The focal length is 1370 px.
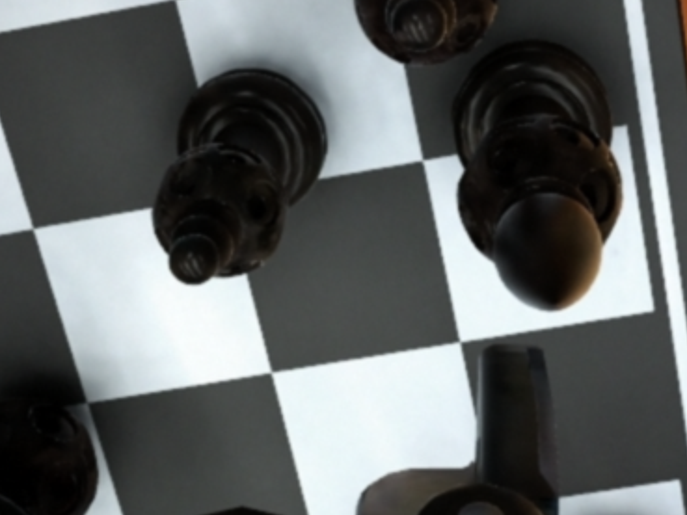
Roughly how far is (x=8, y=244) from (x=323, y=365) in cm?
6.8

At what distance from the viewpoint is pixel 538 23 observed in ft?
0.834

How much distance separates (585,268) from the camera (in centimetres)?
18.3

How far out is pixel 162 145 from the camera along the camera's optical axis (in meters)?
0.269

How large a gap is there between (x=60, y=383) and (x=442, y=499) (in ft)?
0.601

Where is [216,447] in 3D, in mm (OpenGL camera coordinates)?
(-27, -40, -292)

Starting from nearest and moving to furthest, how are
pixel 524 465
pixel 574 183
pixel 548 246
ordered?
pixel 524 465 → pixel 548 246 → pixel 574 183

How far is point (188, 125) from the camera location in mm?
257

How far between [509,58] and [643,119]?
31mm

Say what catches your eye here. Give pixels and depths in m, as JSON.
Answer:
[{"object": "black pointed bishop", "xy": [509, 151], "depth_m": 0.211}]

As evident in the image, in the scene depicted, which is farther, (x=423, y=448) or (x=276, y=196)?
(x=423, y=448)

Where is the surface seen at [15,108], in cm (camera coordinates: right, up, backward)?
(-6.3, 2.9, -26.8)

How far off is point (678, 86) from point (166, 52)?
9.7 centimetres

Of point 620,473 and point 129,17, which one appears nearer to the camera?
point 129,17

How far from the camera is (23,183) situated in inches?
10.78

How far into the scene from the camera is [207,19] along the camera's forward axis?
0.259 m

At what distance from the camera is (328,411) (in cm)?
28.7

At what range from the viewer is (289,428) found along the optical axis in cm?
28.9
